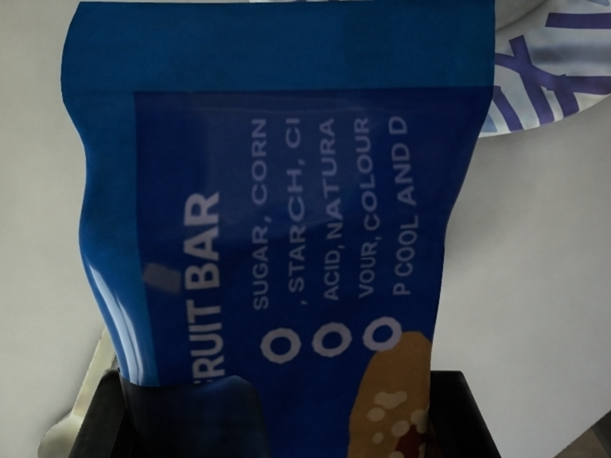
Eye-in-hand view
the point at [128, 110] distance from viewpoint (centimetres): 7
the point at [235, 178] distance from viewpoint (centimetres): 7
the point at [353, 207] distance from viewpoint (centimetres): 7
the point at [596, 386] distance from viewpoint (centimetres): 35
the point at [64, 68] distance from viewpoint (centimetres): 7
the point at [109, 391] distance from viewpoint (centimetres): 8
